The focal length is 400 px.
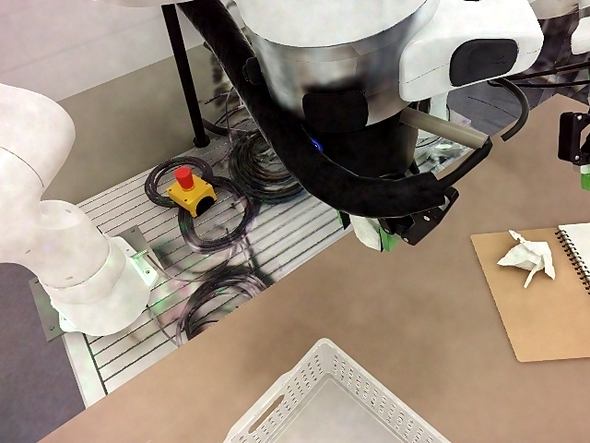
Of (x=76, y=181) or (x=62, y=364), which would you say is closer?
(x=76, y=181)

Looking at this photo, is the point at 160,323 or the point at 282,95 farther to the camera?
the point at 160,323

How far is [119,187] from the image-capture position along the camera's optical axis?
3.374 feet

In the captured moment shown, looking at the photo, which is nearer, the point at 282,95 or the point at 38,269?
the point at 282,95

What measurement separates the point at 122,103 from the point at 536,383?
4.366 ft

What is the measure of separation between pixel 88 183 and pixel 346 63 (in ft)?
3.580

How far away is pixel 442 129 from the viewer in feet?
0.642

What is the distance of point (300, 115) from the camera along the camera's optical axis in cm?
19.6

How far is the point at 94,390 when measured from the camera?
700 millimetres

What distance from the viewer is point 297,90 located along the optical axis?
0.182 meters

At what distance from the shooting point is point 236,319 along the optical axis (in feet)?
1.973

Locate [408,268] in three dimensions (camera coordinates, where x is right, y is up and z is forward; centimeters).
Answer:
(17.9, -7.3, 62.5)

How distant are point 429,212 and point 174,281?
0.676 metres

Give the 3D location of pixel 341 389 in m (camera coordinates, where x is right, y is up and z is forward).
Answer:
(0.060, -0.216, 0.519)

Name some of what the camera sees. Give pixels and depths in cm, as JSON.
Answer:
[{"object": "crumpled paper", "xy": [527, 256], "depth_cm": 57.5}, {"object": "brown spiral notebook", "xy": [574, 332], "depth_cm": 53.0}, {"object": "white plastic basket", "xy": [331, 396], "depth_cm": 51.5}]

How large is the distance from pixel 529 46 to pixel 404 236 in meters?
0.155

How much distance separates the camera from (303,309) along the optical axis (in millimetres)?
600

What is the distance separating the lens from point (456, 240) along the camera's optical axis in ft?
2.128
